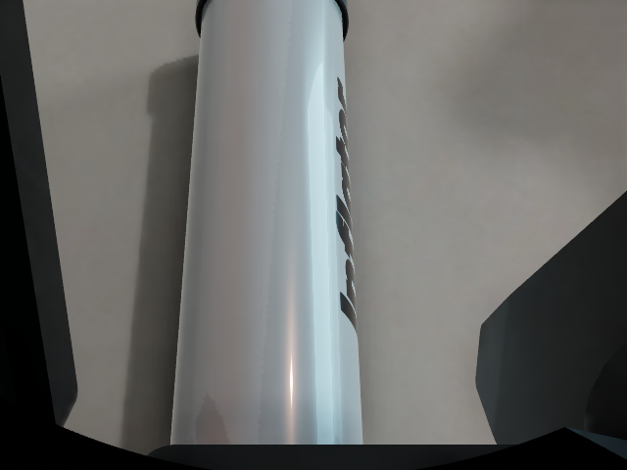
Point 421,2 appears at a camera distance of 218 millimetres.
The depth of point 246,130 exceeds that of point 334,406 by 23 millimetres.
Out of point 133,333 and point 203,262, the one further from the camera is point 133,333.
